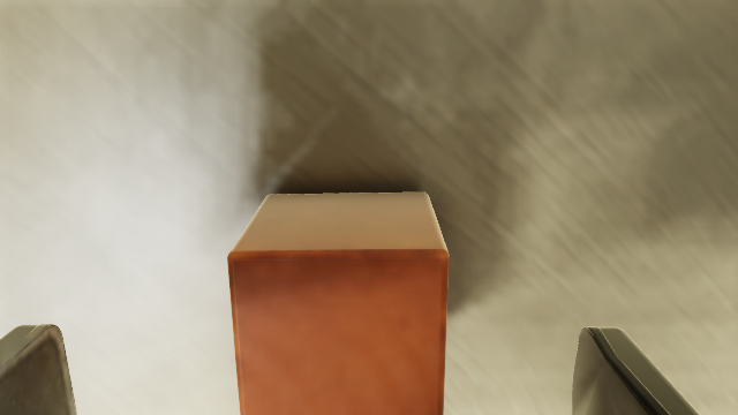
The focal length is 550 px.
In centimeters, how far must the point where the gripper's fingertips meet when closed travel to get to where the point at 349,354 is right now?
0.7

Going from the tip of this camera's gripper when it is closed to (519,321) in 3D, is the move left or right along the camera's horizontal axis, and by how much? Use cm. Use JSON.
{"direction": "right", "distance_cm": 4.7}

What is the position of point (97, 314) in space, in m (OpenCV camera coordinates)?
(-0.070, 0.028, 0.144)

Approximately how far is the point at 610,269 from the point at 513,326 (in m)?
0.03

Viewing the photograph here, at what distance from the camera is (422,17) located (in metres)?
0.12

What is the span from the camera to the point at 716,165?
131 millimetres

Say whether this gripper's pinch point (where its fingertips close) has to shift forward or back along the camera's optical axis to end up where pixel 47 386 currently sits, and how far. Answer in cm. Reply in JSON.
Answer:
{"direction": "back", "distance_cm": 1.9}

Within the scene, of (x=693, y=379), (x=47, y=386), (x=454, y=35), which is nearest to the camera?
(x=47, y=386)

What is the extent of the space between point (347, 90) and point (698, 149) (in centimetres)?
8.3

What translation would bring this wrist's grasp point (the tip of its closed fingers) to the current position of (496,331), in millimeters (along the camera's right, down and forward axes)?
(41, 7, 38)

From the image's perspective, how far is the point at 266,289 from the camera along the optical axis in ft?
0.32

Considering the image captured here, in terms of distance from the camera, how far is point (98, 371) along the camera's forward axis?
0.15 m

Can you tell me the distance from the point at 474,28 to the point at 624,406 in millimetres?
83

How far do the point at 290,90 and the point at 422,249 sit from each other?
0.174 ft

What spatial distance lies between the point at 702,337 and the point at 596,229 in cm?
4.3

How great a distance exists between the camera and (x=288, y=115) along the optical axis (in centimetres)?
12.8

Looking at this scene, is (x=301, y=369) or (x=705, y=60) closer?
(x=301, y=369)

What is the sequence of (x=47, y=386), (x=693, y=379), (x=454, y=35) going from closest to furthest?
(x=47, y=386)
(x=454, y=35)
(x=693, y=379)

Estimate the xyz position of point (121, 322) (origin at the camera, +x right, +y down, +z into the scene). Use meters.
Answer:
(-0.064, 0.030, 0.144)

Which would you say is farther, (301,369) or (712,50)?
(712,50)

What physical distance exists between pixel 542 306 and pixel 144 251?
0.333 feet

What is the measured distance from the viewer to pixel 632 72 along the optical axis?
0.12 metres

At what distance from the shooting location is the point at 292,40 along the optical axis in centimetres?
12.4

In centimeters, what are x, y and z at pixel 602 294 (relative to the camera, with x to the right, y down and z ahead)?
(5.9, 2.2, 14.1)

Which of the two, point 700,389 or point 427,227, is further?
point 700,389

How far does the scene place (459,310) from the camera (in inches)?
5.62

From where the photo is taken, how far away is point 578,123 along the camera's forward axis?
0.421 feet
